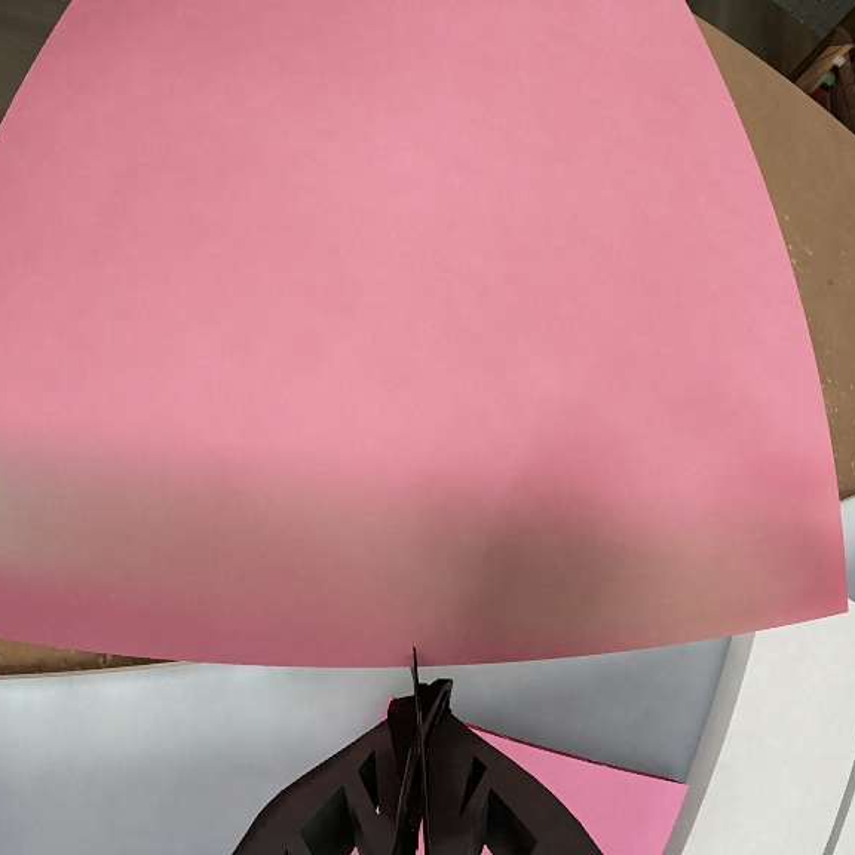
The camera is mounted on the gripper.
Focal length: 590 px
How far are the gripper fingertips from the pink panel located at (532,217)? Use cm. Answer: 9.2
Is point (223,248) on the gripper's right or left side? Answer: left
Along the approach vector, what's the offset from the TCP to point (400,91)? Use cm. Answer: 6.3
